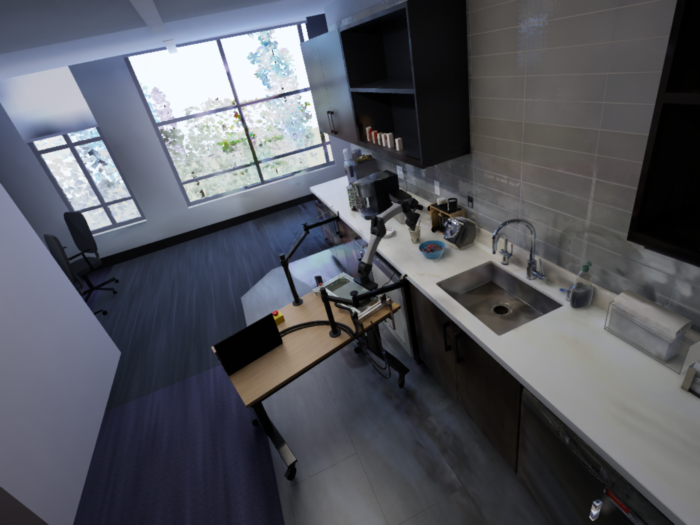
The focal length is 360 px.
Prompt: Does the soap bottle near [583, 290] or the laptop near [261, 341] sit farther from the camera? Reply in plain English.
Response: The laptop lies farther out.

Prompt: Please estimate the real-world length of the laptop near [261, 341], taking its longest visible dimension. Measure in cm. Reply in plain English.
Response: It's about 35 cm long.

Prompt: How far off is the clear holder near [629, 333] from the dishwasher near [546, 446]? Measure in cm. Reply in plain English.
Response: They're about 59 cm apart.

